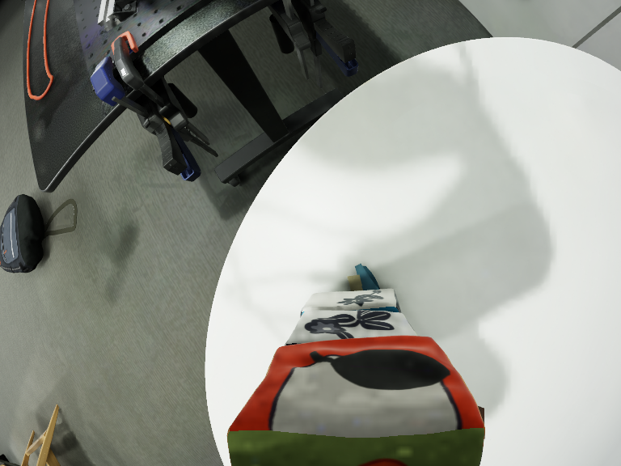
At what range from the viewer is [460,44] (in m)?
0.292

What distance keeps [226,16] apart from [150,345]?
1.245 meters

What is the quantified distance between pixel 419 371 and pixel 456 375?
0.046 feet

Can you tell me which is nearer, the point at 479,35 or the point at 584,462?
the point at 584,462

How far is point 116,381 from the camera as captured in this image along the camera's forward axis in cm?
117.2

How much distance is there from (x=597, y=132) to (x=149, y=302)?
1408mm

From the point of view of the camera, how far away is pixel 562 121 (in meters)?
0.274

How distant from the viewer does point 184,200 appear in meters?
1.122

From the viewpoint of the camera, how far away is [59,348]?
1234mm

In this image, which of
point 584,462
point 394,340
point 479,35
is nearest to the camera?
point 394,340

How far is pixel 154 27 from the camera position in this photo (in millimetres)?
281

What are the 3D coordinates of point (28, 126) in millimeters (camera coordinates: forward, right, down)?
(325, -437, -169)

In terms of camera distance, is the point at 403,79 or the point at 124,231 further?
the point at 124,231

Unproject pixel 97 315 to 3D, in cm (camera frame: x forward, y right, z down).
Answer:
(118.5, -99.9, 35.1)

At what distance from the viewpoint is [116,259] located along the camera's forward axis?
1.167 m

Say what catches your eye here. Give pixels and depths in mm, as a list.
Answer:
- bag [16, 234]: 1074 mm

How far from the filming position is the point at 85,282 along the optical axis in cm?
119.7

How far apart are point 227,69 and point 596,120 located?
1.954 ft
